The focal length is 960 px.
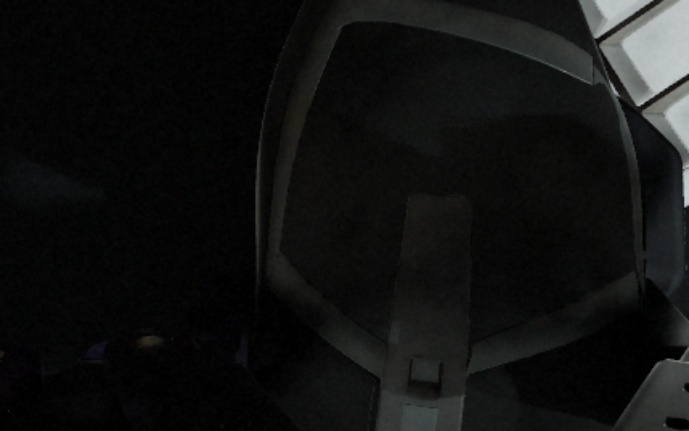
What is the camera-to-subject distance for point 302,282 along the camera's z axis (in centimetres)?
15.4

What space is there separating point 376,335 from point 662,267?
0.215 feet

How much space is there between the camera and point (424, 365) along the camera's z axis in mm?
151

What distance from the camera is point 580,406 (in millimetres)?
152

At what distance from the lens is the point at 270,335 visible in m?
0.160

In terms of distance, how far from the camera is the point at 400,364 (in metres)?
0.152

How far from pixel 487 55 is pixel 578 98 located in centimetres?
1.6

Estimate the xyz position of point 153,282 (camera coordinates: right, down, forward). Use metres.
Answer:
(-0.049, 0.017, 0.253)

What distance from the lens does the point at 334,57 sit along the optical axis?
155mm

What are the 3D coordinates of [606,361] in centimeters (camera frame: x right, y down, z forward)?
(4.0, 2.2, 14.9)

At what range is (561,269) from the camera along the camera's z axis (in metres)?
0.144

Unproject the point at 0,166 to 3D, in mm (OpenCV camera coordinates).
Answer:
(-86, -13, 248)

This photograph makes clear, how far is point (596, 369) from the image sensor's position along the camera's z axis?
149 mm

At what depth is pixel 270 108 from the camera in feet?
0.538

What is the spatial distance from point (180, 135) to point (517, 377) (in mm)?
125

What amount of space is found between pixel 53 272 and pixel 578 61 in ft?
0.517
